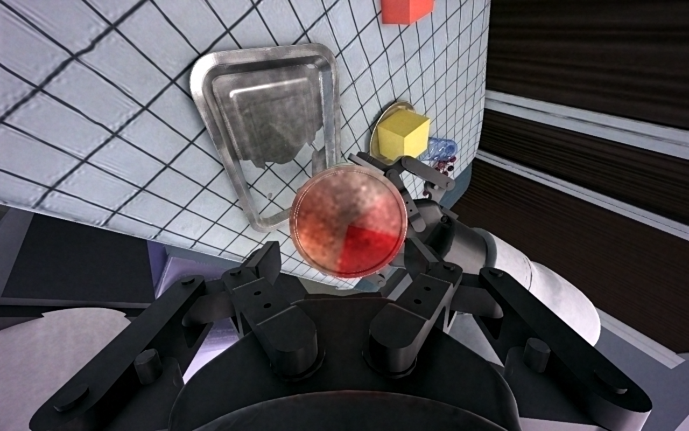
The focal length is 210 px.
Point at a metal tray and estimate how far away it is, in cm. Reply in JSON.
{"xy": [253, 84], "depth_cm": 25.5}
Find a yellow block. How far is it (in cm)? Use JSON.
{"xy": [414, 136], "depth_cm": 39.7}
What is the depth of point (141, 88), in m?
0.201
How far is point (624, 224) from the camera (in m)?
0.800
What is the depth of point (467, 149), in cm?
77.2
